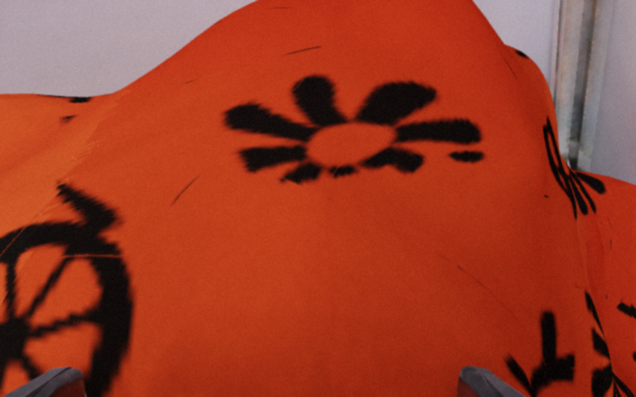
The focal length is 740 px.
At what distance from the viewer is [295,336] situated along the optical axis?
17.3 centimetres

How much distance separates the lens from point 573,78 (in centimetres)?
52.2

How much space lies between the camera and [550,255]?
0.775 ft

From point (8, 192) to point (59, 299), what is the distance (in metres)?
0.059

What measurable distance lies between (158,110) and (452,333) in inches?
4.60

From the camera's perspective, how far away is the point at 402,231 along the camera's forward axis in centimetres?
20.2

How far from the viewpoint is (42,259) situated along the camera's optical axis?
19.0 centimetres

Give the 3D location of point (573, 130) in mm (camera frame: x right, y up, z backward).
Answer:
(203, 54, -586)

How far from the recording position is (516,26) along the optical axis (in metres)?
0.534

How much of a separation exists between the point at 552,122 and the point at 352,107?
12.9cm

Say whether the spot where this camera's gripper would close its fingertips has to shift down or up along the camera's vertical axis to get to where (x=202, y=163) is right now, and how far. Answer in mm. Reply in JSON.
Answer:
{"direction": "up", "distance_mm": 40}

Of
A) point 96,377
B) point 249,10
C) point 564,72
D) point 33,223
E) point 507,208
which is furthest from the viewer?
point 564,72

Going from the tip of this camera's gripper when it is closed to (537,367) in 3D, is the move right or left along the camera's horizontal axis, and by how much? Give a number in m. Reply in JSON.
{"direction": "right", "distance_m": 0.069}

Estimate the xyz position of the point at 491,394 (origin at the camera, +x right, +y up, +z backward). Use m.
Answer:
(0.030, -0.034, -0.126)

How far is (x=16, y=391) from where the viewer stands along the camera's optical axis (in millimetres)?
124

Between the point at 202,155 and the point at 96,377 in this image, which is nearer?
the point at 96,377

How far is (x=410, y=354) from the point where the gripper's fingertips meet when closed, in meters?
0.051

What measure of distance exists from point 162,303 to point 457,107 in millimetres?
117

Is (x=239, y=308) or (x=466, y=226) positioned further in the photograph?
(x=466, y=226)

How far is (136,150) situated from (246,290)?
0.212 ft

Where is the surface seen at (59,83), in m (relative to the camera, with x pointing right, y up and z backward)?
(-0.201, 0.089, -0.573)

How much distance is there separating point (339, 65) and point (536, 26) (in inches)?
13.32

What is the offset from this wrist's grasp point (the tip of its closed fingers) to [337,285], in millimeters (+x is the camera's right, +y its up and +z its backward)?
(15, 8, -45)

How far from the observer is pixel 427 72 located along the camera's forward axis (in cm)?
24.8

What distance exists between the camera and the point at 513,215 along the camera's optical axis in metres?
0.224

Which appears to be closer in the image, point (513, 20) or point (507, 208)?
point (507, 208)

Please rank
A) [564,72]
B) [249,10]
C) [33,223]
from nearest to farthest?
[33,223]
[249,10]
[564,72]
